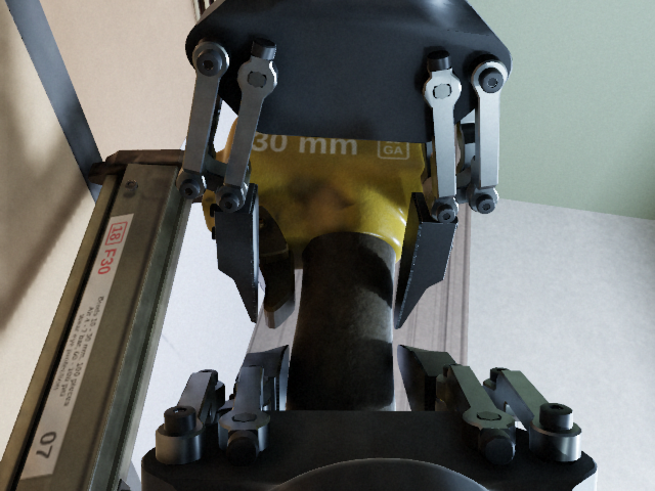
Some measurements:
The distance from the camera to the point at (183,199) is 26.0 cm.
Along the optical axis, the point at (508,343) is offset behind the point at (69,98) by 172.9 cm.
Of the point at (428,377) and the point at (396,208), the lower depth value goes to the point at (428,377).
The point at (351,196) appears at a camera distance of 24.0 cm.
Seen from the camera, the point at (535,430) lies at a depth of 11.5 cm.
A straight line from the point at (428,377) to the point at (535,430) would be 5.9 cm long.
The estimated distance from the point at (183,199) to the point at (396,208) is 9.7 cm.
